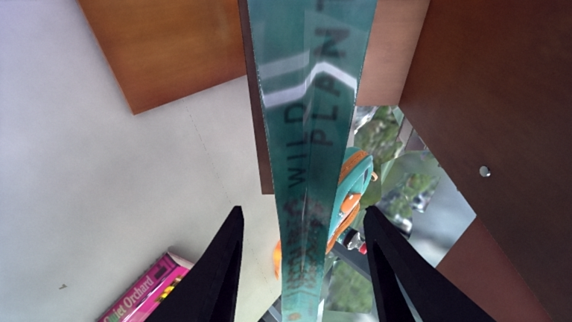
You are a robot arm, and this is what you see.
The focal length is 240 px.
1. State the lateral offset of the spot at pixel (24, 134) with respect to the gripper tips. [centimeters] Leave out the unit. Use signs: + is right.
-22.2
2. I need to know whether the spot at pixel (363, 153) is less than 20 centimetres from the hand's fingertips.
no
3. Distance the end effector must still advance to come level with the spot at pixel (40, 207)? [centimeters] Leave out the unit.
6.5
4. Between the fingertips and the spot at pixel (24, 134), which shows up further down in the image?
the fingertips
